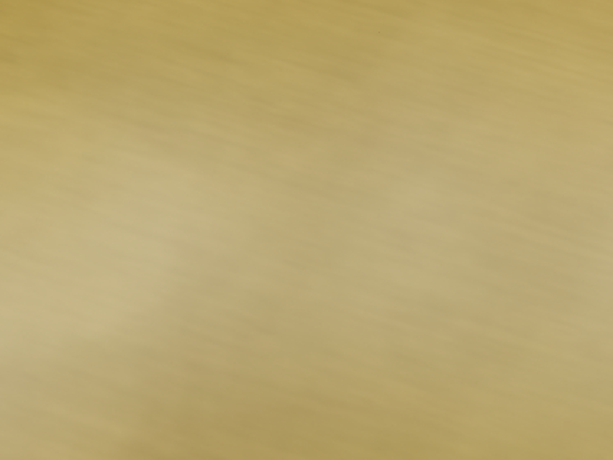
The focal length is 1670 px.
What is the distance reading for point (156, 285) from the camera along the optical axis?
0.406 meters

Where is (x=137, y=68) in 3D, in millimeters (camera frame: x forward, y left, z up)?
(454, 46, 44)

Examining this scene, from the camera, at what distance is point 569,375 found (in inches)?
15.53

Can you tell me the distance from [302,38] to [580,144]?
0.274 ft

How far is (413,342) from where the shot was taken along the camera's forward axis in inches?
15.69

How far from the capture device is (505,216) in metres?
0.426

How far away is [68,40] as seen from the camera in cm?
46.0

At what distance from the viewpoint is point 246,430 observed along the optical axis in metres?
0.380

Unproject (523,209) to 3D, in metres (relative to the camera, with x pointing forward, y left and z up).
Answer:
(0.428, -0.056, 0.005)

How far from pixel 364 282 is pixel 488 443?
0.053 meters

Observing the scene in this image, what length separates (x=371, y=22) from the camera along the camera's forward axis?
471 millimetres

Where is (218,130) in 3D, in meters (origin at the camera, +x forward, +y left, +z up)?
(0.441, 0.023, 0.026)

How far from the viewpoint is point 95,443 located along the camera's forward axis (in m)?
0.377

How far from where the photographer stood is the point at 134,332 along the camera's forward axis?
397 millimetres

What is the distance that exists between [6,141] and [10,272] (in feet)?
0.143
